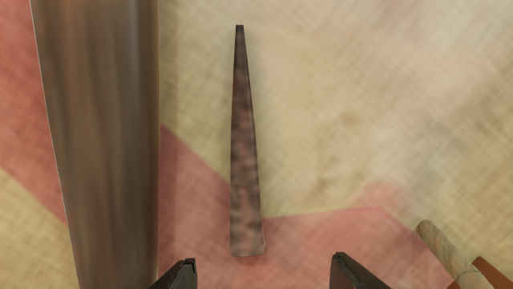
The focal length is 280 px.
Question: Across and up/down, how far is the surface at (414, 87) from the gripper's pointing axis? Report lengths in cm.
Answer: Right by 7.1 centimetres, up by 4.8 centimetres.

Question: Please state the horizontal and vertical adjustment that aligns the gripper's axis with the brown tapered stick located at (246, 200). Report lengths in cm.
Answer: Left by 0.6 centimetres, up by 0.4 centimetres.

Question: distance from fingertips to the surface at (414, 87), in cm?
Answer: ~10.5 centimetres.

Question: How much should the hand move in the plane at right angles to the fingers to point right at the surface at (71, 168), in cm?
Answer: Left by 6.9 centimetres, up by 2.6 centimetres.

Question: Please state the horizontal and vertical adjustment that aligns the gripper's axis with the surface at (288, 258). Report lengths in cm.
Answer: Right by 1.4 centimetres, down by 3.4 centimetres.

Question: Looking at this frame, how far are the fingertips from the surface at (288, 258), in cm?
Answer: ~5.6 centimetres.

